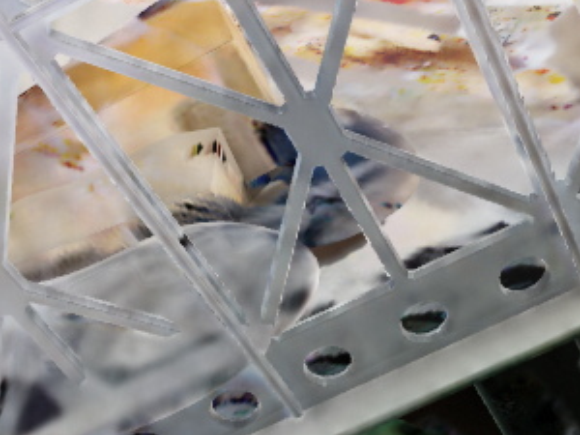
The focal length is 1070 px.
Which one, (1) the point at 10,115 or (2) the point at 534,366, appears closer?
(1) the point at 10,115

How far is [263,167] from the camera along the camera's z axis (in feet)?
0.75

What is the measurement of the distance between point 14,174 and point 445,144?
0.10 m

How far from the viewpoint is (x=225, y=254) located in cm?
20.6

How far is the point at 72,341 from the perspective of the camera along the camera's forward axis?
0.671 feet

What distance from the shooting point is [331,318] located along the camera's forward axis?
0.20 metres

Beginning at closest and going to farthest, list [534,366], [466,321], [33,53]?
[33,53] → [466,321] → [534,366]

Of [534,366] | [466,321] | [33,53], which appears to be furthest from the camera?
[534,366]

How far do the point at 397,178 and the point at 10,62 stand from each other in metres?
0.08

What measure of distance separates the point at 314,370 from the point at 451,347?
30mm

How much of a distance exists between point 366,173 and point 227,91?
5.6cm

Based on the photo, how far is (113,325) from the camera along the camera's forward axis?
7.99 inches

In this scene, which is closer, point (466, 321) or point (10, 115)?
point (10, 115)

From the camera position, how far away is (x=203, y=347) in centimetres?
19.9

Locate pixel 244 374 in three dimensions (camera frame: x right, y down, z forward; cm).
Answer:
(-0.9, 3.0, 20.7)

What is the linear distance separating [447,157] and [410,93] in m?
0.04

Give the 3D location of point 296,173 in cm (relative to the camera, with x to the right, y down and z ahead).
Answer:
(0.1, -0.8, 18.2)

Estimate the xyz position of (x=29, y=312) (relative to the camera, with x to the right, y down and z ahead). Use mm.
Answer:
(-46, 17, 194)

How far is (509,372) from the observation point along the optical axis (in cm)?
52.0

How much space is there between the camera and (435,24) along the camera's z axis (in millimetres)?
305

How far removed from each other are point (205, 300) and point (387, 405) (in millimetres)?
41

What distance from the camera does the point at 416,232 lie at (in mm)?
237
